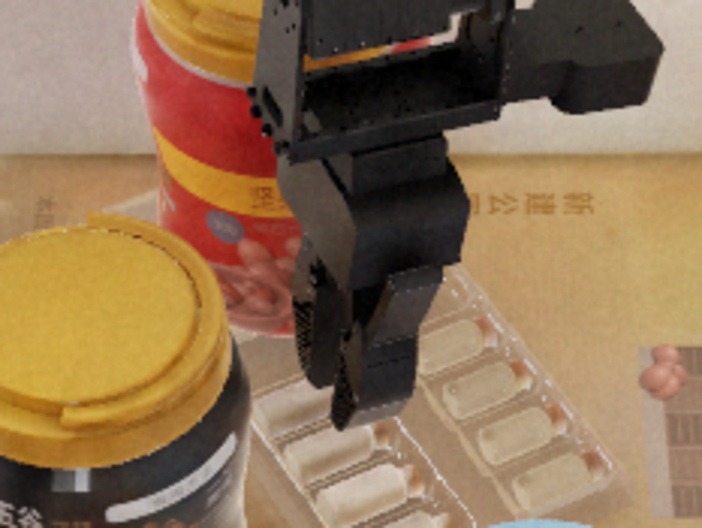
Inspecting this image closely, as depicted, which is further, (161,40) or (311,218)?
(161,40)

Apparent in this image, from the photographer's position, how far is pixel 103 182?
160.7cm

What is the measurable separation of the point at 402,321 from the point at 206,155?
0.496 ft

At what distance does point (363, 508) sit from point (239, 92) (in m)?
0.205

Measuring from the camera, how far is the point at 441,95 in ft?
4.193

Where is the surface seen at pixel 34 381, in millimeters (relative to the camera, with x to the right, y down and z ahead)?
(-129, 48, 1238)

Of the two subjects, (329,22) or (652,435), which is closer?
(329,22)

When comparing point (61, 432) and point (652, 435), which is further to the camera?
point (652, 435)

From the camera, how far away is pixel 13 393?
1236 millimetres

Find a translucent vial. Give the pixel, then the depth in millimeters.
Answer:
(513, 429), 1446 millimeters

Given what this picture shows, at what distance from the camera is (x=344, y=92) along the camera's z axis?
1.273 metres

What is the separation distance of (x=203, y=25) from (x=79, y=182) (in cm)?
27.1

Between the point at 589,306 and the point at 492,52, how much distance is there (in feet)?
1.016

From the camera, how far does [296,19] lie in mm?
1196

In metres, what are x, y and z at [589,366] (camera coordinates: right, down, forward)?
(0.118, 0.051, 1.509)

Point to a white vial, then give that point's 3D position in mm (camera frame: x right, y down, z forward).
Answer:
(360, 505), at (4, 112, 1417)

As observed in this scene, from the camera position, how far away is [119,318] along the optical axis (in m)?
1.262

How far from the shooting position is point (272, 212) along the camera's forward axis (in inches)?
55.89

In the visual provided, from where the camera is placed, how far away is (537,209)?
5.208 ft
